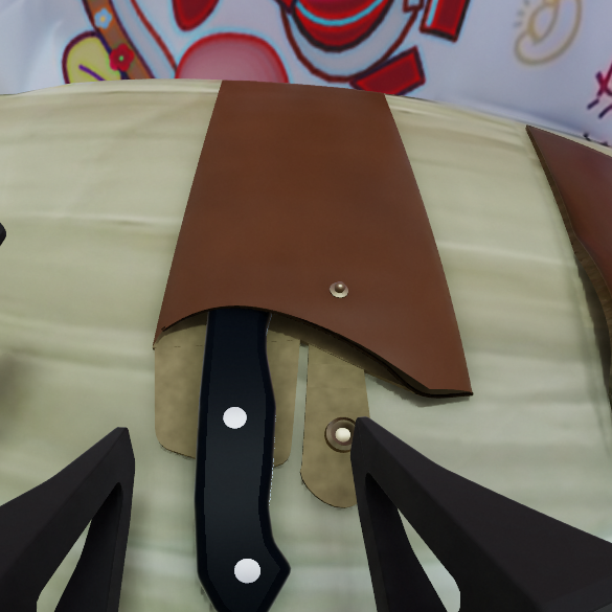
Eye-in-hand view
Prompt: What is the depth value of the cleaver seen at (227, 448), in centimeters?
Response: 13.3 cm

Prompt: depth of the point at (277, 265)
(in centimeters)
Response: 17.5 cm

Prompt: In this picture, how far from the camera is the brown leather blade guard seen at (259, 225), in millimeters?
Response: 188 mm

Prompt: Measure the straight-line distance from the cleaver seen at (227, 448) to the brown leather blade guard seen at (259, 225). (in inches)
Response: 3.8 in

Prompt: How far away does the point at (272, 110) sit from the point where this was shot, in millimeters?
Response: 254 mm

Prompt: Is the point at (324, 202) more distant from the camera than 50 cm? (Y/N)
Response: N

